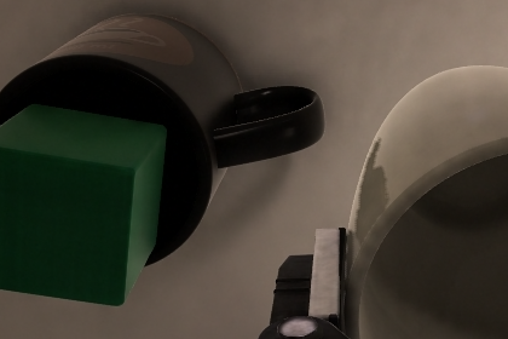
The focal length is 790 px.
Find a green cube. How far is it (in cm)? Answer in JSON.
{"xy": [34, 181], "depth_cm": 24.5}
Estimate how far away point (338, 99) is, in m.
0.38
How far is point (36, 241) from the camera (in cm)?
25.3
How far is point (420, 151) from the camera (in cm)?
13.9
